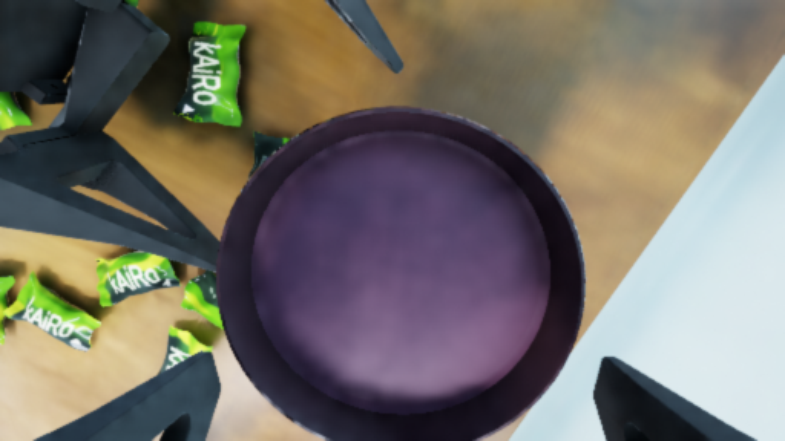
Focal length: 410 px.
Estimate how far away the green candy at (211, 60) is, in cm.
18.4
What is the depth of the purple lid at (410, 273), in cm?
10.4
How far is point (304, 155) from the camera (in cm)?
10.4
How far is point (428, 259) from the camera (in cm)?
11.3
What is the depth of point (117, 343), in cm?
22.4
